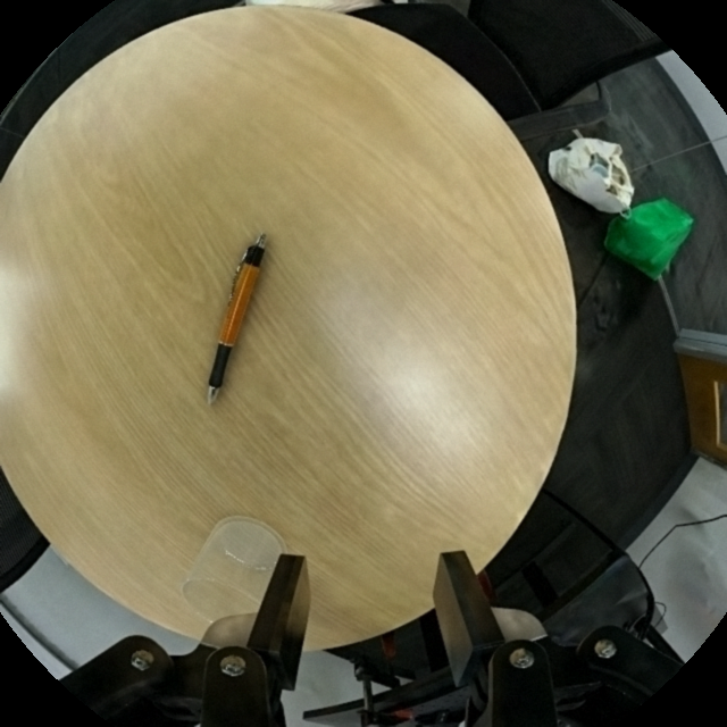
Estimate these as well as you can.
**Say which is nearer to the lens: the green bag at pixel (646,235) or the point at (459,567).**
the point at (459,567)

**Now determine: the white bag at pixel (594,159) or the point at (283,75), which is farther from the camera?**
the white bag at pixel (594,159)

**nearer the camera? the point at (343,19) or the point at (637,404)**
the point at (343,19)

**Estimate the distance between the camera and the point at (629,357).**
101 centimeters

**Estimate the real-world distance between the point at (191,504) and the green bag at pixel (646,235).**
142 centimeters

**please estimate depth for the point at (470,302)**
23 centimeters

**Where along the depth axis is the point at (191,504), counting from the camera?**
25 centimeters

